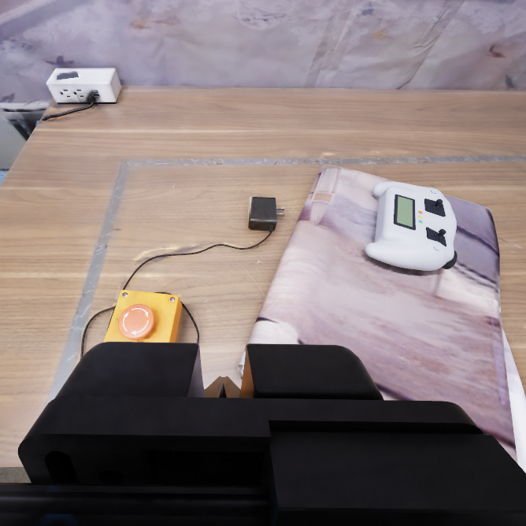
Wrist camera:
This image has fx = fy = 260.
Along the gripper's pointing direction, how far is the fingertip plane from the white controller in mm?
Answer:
213 mm.
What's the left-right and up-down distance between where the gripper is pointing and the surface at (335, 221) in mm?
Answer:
169 mm right; 9 mm up.
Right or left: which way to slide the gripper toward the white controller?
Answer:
Right.
